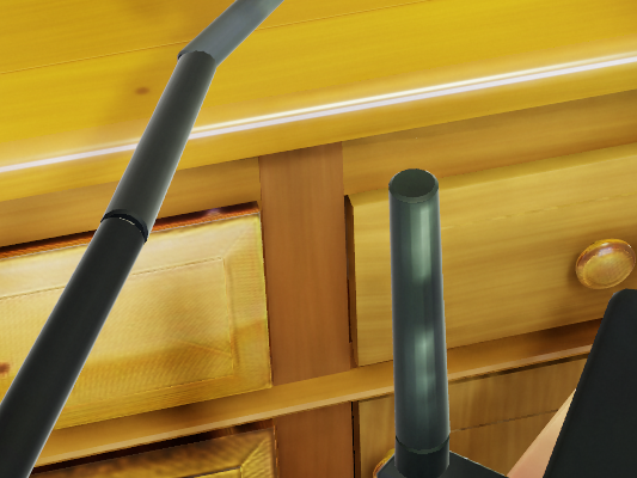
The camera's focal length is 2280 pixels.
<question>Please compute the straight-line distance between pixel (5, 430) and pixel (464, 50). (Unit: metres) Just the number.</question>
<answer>0.49</answer>
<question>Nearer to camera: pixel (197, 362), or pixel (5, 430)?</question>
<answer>pixel (5, 430)</answer>
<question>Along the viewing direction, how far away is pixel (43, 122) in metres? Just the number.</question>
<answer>1.37</answer>
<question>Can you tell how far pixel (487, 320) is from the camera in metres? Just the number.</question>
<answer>1.57</answer>
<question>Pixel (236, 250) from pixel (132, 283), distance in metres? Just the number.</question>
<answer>0.07</answer>
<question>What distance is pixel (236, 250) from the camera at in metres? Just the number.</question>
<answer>1.48</answer>
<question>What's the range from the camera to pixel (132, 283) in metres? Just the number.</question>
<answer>1.47</answer>
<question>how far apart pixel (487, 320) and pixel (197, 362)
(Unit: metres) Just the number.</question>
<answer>0.20</answer>
